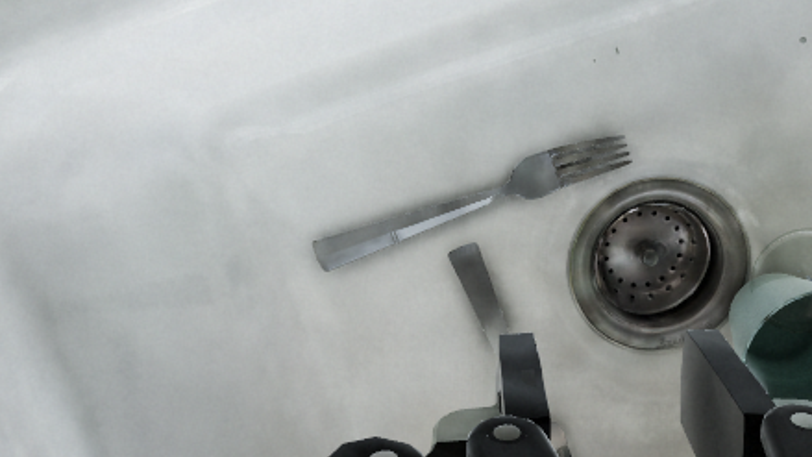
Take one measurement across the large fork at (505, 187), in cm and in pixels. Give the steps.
Physical size ≈ 20.0 cm
Edges: (316, 260), (620, 144)
Size in pixels = √((620 - 316)² + (260 - 144)²) = 325 px
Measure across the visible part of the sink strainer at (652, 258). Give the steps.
Physical size ≈ 7.8 cm
Edges: (593, 258), (710, 258)
Size in pixels = 710 - 593 = 117 px
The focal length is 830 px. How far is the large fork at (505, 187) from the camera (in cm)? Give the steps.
Distance = focal length × physical size / size in pixels = 830 × 20.0 / 325 = 51.1 cm
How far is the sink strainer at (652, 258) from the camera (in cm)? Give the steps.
Distance = focal length × physical size / size in pixels = 830 × 7.8 / 117 = 55.3 cm
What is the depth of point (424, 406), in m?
0.545
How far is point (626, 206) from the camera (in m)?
0.528
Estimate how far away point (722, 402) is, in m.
0.146
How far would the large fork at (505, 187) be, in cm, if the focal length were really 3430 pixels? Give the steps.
Distance = focal length × physical size / size in pixels = 3430 × 20.0 / 325 = 211.1 cm
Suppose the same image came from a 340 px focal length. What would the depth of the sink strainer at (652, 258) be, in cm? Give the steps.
Distance = focal length × physical size / size in pixels = 340 × 7.8 / 117 = 22.7 cm
